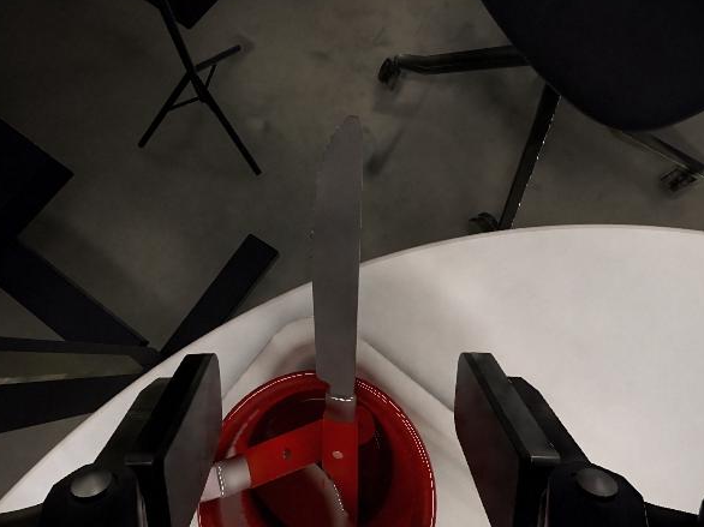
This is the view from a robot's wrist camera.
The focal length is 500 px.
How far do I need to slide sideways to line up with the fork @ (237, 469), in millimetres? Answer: Left 38 mm.
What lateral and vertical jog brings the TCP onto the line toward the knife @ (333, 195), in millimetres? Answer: Left 1 mm, up 37 mm.
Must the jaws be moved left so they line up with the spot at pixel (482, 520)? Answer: No.
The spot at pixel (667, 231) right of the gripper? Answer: Yes.
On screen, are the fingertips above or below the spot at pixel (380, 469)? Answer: Above.
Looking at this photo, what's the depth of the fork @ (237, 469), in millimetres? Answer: 189 mm.
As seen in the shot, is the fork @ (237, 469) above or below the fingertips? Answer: Below.
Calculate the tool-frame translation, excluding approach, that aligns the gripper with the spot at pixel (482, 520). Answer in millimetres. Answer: Right 76 mm, down 145 mm.
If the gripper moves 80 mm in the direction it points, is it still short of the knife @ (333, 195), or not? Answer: No.
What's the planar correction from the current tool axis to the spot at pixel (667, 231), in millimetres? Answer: Right 202 mm, down 12 mm.
